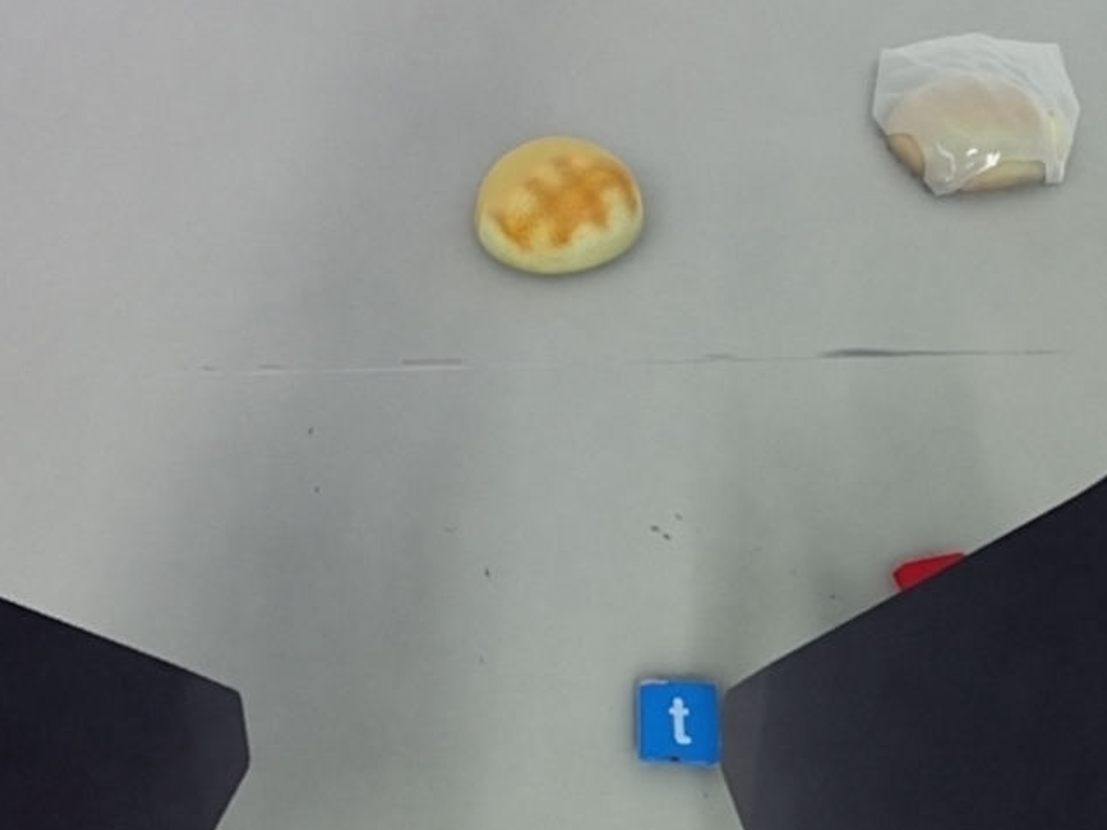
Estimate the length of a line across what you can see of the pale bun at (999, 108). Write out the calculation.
Physical size ≈ 13.0 cm
Endpoints: (880, 126), (1076, 98)
Size in the image = √((1076 - 880)² + (126 - 98)²) = 198 px
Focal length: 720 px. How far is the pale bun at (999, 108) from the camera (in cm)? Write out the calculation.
Distance = focal length × physical size / size in the image = 720 × 13.0 / 198 = 47.3 cm
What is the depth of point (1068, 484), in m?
0.357
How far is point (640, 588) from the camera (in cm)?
33.3
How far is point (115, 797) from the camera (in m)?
0.067
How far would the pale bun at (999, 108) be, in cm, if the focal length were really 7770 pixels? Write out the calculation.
Distance = focal length × physical size / size in the image = 7770 × 13.0 / 198 = 510.2 cm
